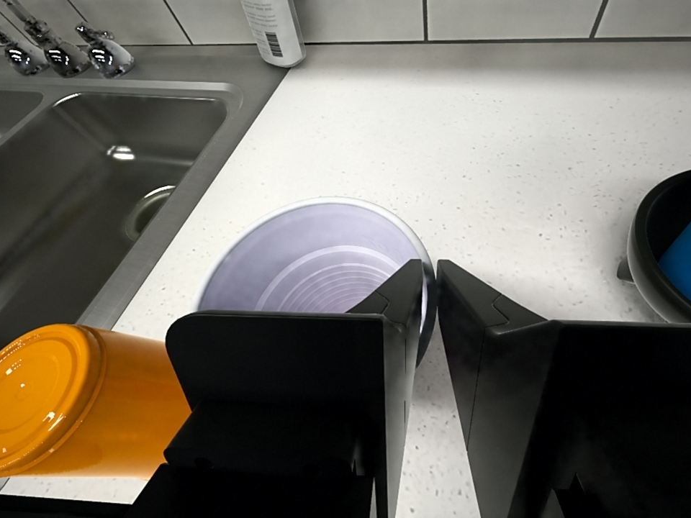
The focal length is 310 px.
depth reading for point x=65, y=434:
13.8 cm.
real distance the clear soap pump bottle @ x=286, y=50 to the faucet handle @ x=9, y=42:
52.1 cm.
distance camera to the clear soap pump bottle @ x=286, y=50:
43.4 cm.
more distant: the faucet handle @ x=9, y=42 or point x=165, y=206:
The faucet handle @ x=9, y=42.
